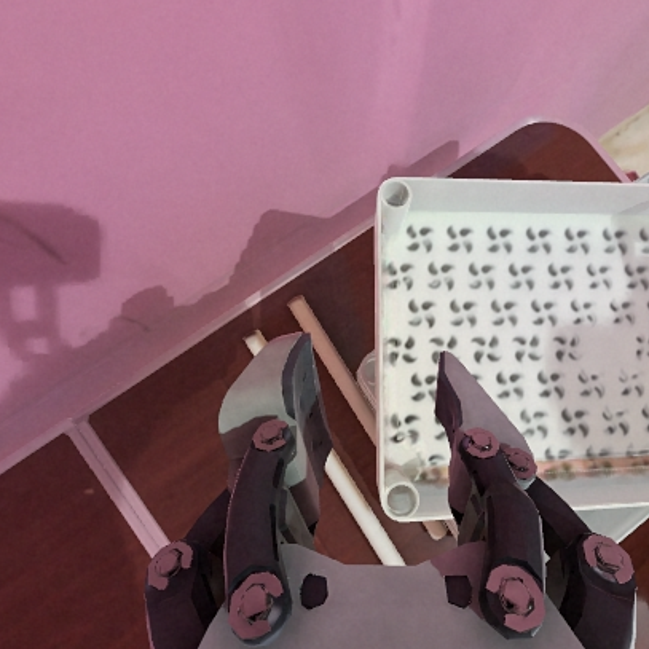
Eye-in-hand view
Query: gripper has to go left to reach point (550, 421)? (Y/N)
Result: N
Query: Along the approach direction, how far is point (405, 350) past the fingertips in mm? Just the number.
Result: 52
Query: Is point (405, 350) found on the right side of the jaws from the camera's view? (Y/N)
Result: Y
